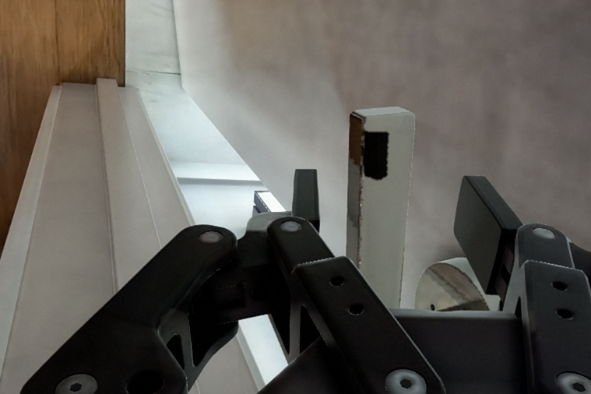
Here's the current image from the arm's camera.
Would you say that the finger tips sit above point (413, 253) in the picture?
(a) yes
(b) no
(a) yes
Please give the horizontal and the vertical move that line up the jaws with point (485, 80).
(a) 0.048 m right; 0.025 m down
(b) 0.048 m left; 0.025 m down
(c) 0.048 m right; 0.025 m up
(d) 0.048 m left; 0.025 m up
(c) 0.048 m right; 0.025 m up
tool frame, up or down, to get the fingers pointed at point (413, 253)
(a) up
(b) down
(b) down
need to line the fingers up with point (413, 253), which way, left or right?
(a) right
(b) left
(a) right
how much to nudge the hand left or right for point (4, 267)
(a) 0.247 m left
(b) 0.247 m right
(a) 0.247 m left
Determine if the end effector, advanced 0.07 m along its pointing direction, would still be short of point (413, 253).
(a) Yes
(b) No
(a) Yes
